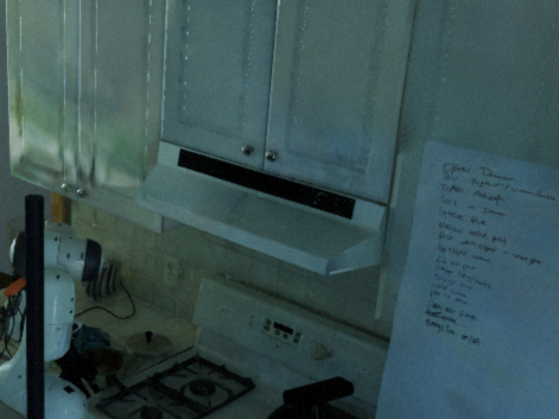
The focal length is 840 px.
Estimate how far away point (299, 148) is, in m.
2.134
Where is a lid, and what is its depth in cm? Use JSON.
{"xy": [144, 349], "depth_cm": 277.7}
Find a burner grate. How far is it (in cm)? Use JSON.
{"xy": [167, 392], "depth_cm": 258.5}
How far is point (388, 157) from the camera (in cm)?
196.3
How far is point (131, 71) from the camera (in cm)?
250.0
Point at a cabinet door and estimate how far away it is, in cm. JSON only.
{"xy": [56, 135], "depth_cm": 281.4}
